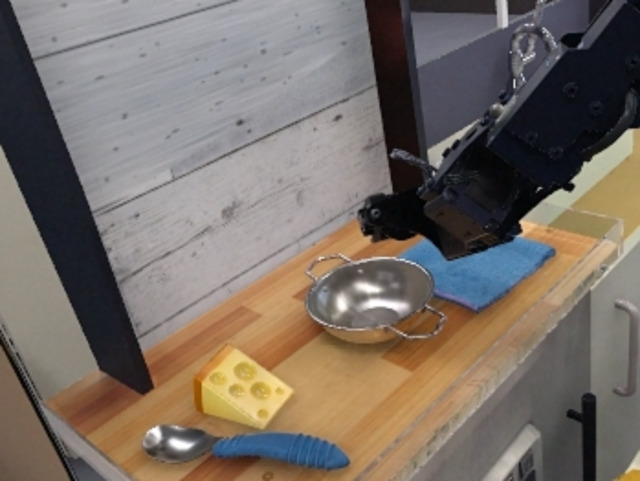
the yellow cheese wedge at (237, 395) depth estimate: 456 millimetres.
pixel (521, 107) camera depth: 258 millimetres.
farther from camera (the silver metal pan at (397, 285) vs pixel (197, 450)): The silver metal pan at (397, 285).
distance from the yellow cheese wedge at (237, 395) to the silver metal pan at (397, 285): 157 millimetres.
